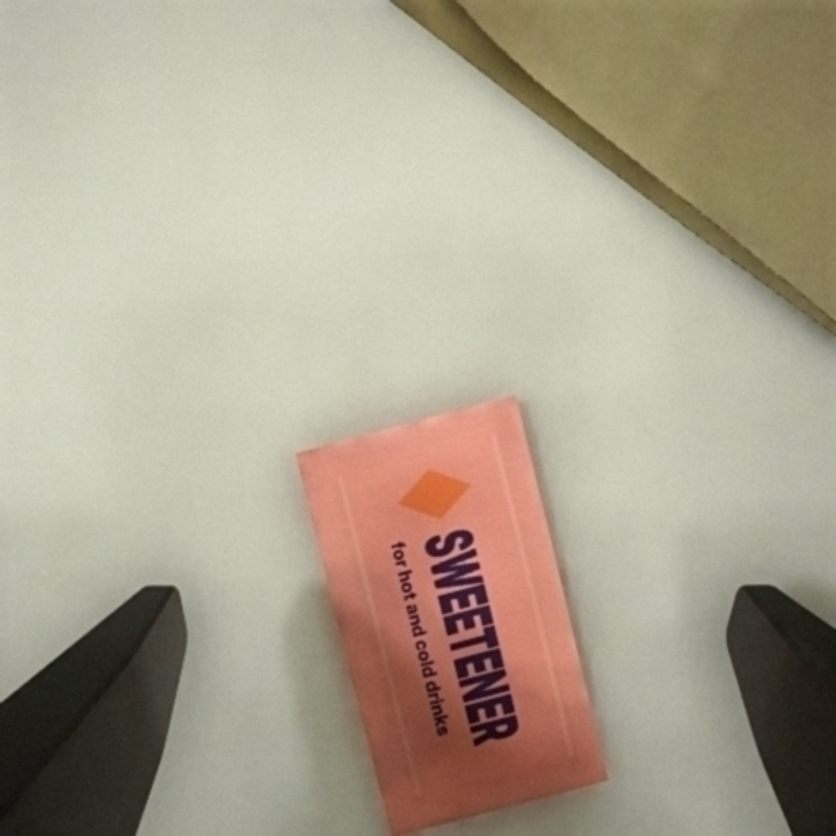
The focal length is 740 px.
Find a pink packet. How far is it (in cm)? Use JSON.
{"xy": [497, 711], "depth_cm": 11.5}
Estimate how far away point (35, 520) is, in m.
0.12
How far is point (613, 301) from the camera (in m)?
0.12
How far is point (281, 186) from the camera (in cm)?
12.3
